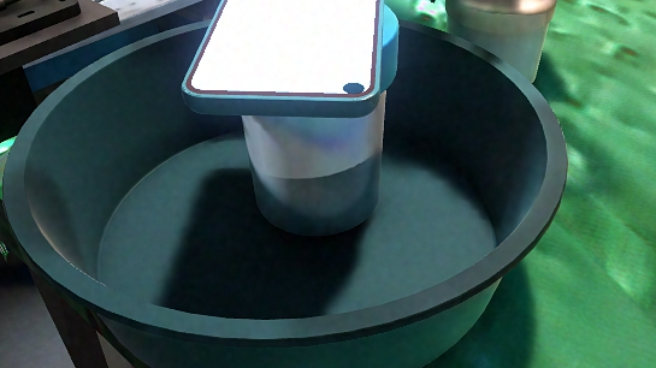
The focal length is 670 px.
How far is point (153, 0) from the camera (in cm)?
108.3
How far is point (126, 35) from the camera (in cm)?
144.8
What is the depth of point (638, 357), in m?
0.313
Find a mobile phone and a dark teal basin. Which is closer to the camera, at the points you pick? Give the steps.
Mobile phone: pixel (275, 18), depth ≈ 30.2 cm
Dark teal basin: pixel (256, 295), depth ≈ 33.8 cm
Comparison: 30.2 < 33.8
Answer: mobile phone
